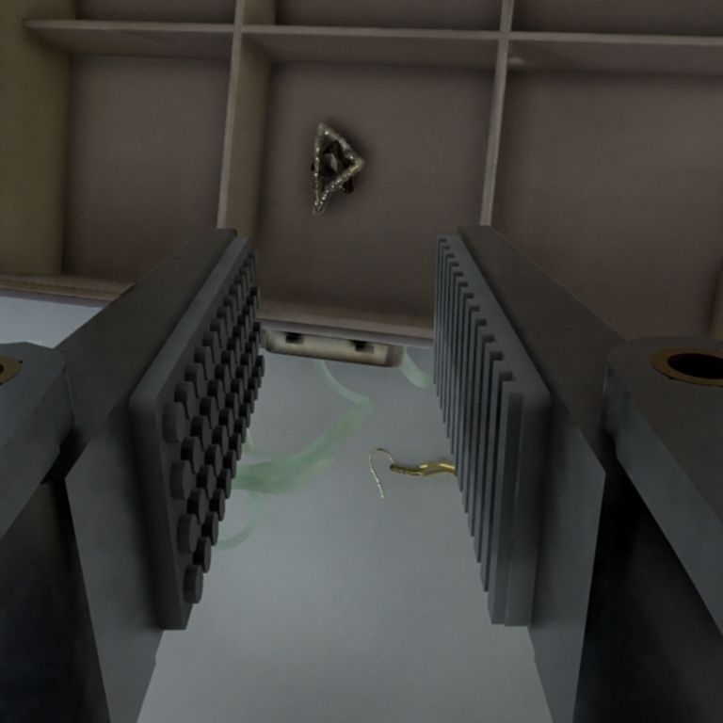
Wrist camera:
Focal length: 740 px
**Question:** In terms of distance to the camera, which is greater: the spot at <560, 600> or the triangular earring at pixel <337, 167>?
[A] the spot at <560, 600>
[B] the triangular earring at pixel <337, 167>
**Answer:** B

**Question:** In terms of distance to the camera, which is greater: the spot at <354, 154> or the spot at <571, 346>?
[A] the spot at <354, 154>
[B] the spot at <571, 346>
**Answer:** A

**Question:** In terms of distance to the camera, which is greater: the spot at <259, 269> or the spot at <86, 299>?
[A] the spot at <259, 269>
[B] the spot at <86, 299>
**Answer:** A

